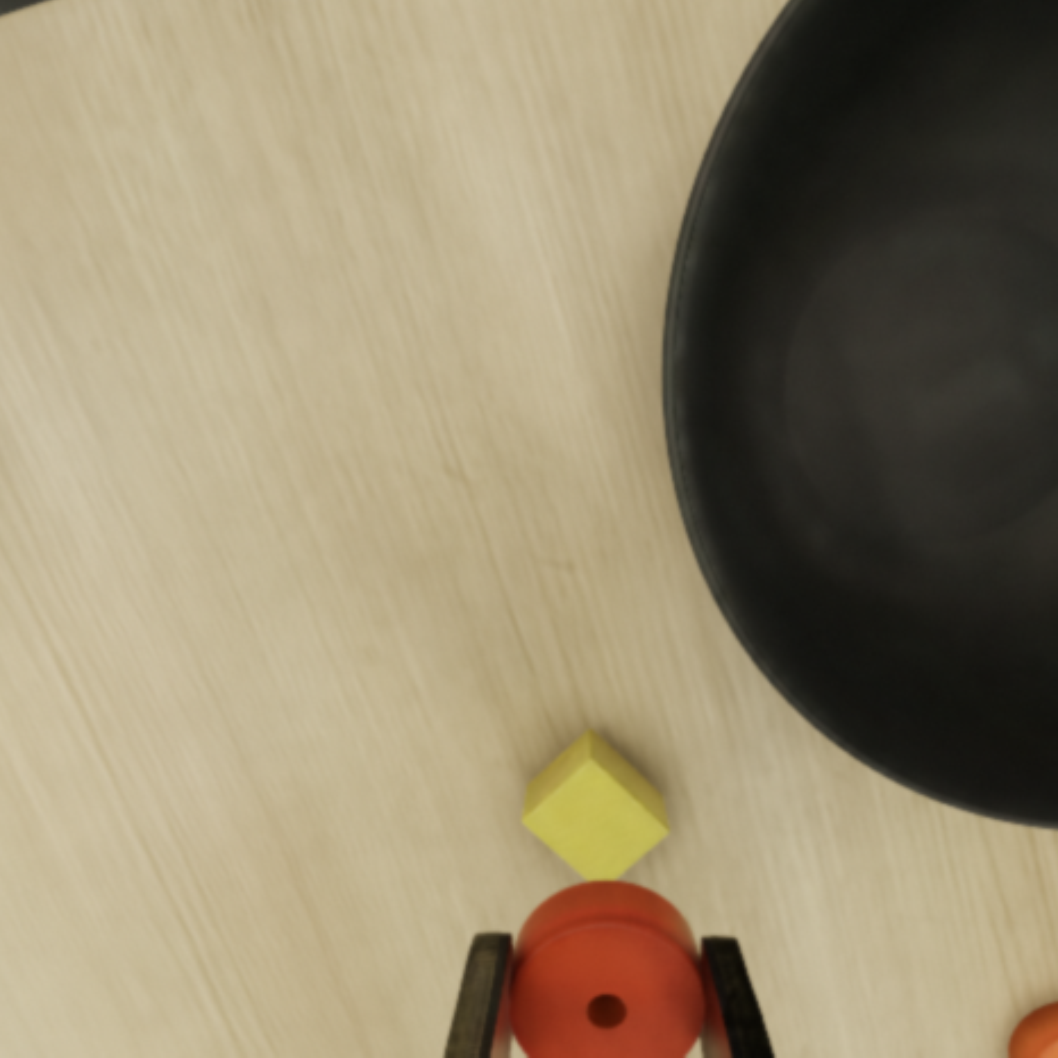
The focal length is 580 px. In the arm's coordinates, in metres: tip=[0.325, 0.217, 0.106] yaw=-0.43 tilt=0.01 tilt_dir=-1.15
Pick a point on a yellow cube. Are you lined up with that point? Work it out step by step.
Yellow cube: pixel (602, 786)
Going straight down, the gripper lands at: (598, 803)
Error right in the picture ≈ 0.001 m
Error up in the picture ≈ 0.005 m
Picture right, in the arm's axes = (cos(yaw), sin(yaw)) = (cos(-0.43), sin(-0.43)) = (0.909, -0.417)
Picture up, in the arm's axes = (-sin(yaw), cos(yaw)) = (0.417, 0.909)
Move = error right × picture right + error up × picture up = 0.001 × (0.909, -0.417) + 0.005 × (0.417, 0.909) = (0.003, 0.004) m
Target = tip + move = (0.325, 0.217) + (0.003, 0.004) = (0.328, 0.221) m
Distance to move = √(0.003² + 0.004²) = 0.005 m
Lined up (within 0.02 m)? 0.005 < 0.02, so yes
